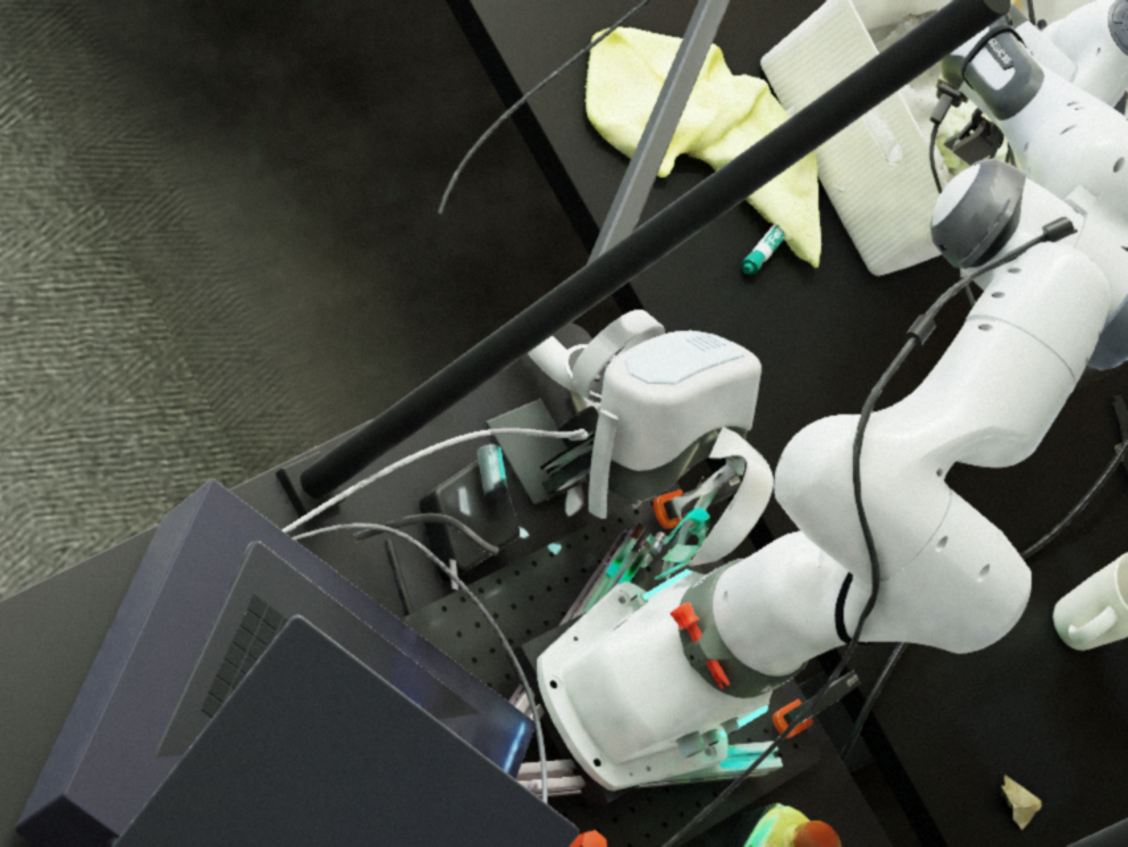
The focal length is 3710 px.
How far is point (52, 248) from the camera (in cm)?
428.2
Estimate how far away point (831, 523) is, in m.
3.104
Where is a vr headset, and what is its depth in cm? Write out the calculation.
Position in the image: (690, 400)
Edge pixels: (681, 330), (681, 567)
Apparent size = 567 − 330 = 237 px
Actual size ≈ 21.8 cm
Depth = focal length × actual size ÷ apparent size = 3710 × 21.8 ÷ 237 = 341.3 cm
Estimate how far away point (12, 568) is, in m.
4.070
